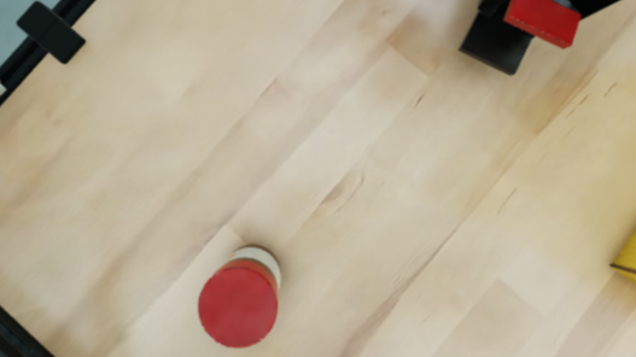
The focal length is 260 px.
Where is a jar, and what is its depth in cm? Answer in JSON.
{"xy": [254, 284], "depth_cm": 14.8}
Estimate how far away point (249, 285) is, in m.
0.148
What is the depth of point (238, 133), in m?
0.204
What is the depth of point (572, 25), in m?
0.137
